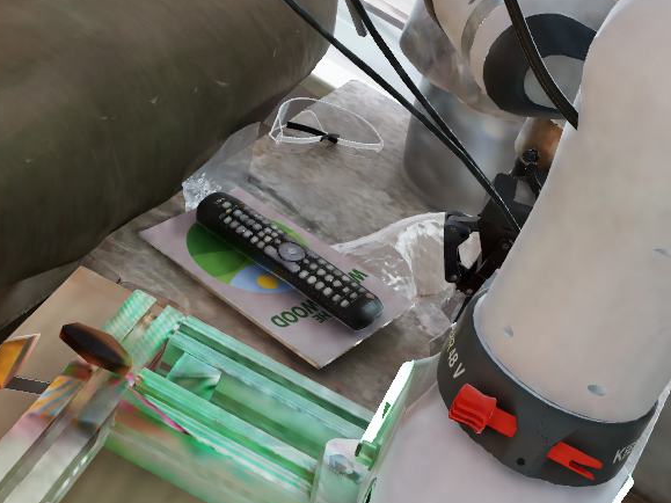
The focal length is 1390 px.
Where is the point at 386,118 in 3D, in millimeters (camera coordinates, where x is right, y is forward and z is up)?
(64, 1753, 166)

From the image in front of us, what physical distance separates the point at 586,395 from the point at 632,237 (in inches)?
4.08

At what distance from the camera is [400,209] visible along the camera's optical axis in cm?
157.3

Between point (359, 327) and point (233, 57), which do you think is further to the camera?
point (233, 57)

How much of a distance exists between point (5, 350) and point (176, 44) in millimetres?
626

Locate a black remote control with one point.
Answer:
(325, 288)

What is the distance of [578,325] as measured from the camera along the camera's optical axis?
0.690 m

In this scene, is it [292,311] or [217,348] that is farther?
[292,311]

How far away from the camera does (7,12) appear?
126.8cm

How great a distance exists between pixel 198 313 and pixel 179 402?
42.7 centimetres

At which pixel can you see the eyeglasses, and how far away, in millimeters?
(350, 130), 1646 millimeters

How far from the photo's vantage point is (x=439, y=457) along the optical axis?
72.3cm

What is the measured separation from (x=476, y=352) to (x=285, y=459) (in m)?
0.164

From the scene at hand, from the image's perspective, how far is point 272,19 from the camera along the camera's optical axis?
1555 millimetres

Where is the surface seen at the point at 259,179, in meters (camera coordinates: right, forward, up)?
(-0.082, 1.506, 0.078)

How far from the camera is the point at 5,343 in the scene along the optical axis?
82.0 centimetres

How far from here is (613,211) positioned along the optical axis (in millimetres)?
638

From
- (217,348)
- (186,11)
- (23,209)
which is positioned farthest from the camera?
(186,11)

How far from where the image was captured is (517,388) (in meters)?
0.714
